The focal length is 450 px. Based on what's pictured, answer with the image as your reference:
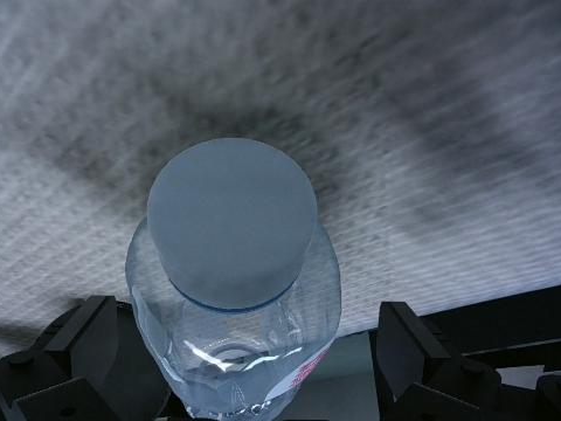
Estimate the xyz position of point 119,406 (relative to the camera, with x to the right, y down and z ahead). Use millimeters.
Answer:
(-76, 92, 208)

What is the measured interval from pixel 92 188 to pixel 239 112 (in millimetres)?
57

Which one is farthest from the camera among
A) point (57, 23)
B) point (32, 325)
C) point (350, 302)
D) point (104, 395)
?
point (32, 325)

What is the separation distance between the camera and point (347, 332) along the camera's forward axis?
11.47 inches

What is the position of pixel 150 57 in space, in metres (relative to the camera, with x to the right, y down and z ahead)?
(-0.028, -0.032, 0.094)

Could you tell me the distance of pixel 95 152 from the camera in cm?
12.0

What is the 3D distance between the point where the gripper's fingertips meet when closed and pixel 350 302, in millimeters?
99

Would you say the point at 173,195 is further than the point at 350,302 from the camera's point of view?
No

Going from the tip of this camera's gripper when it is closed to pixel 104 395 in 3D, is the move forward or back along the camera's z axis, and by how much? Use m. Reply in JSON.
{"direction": "forward", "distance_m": 0.056}

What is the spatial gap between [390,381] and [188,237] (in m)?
0.084

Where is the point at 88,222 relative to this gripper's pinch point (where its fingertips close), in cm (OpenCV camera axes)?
(-5.7, -3.2, 0.3)

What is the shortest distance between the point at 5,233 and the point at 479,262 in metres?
0.189

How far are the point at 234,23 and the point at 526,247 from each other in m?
0.152

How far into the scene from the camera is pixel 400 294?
0.229 meters

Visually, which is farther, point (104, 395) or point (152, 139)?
point (104, 395)

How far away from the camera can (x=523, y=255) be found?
0.625 ft

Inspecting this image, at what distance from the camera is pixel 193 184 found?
9.1 centimetres

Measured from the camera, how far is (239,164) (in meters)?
0.095

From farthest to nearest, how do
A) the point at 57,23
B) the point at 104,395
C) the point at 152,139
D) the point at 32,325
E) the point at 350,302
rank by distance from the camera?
the point at 32,325, the point at 350,302, the point at 104,395, the point at 152,139, the point at 57,23

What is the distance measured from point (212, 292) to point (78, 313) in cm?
5.9

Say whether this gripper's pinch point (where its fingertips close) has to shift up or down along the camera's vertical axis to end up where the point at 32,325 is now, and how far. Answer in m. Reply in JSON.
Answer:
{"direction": "down", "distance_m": 0.033}

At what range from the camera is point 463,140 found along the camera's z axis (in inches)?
4.82

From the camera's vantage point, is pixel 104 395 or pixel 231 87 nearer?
pixel 231 87

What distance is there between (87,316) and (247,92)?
7.5cm

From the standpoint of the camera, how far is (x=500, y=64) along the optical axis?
10.0cm

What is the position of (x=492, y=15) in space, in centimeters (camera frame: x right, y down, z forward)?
(4.0, -3.7, 8.9)

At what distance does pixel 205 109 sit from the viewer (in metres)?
0.108
